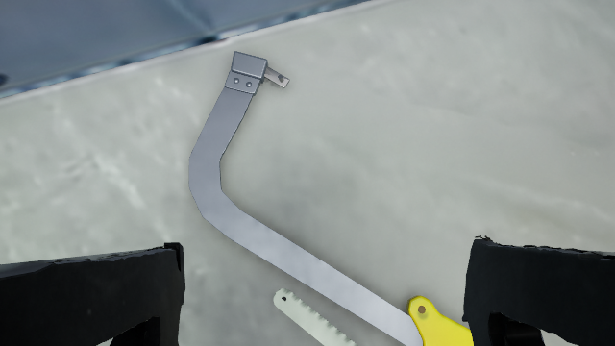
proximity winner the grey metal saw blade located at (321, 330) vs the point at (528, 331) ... The point at (528, 331).
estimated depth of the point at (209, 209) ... 10 in.
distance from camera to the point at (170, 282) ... 3 in.
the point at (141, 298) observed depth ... 2 in.
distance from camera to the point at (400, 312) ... 9 in.
